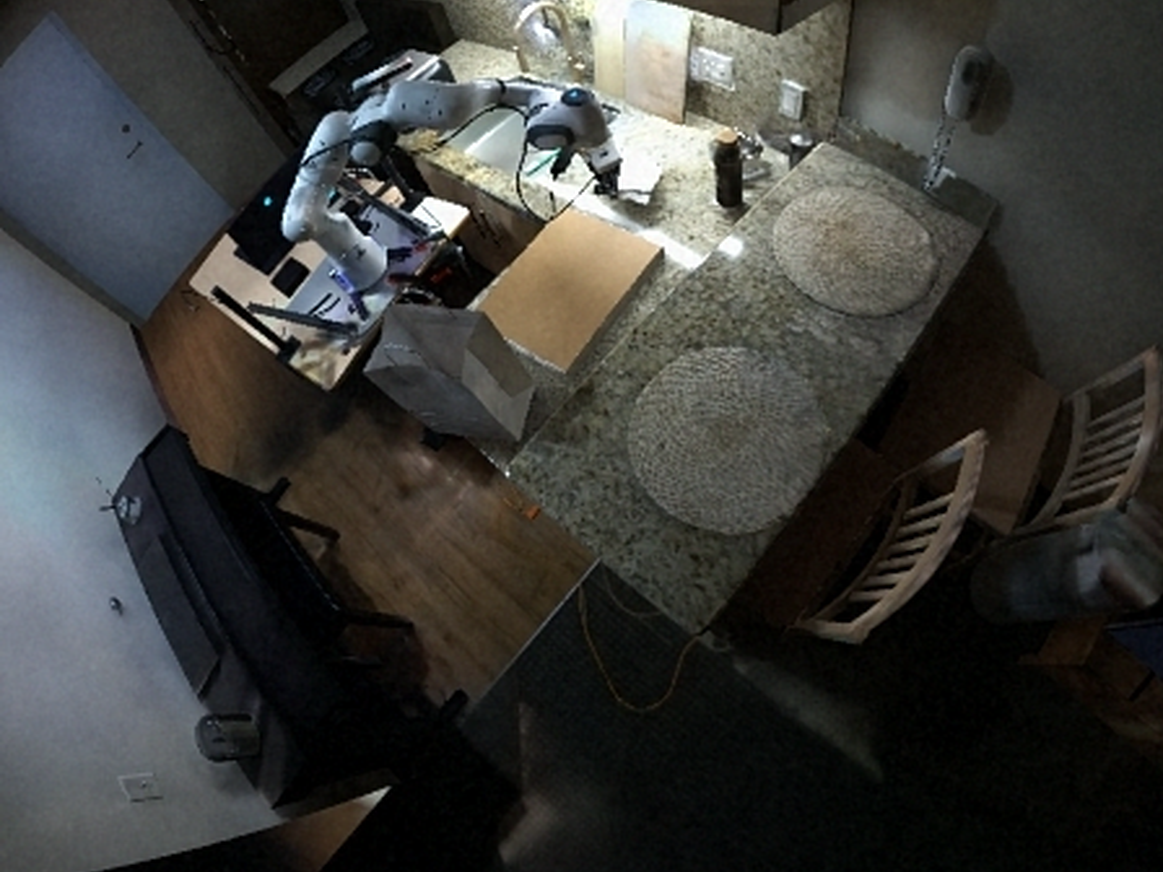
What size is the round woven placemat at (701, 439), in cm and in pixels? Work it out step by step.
Real size ≈ 37.7 cm
Opposite edges: (628, 439), (824, 439)
Size in the image = 824 − 628 = 196 px
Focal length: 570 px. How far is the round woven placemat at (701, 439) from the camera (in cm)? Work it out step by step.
Depth = focal length × real size / size in the image = 570 × 37.7 / 196 = 109.6 cm
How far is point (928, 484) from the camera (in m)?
1.332
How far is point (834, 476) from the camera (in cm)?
135.0
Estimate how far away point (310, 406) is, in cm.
235.7
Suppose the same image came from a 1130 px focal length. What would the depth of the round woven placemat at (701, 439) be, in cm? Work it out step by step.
Depth = focal length × real size / size in the image = 1130 × 37.7 / 196 = 217.4 cm
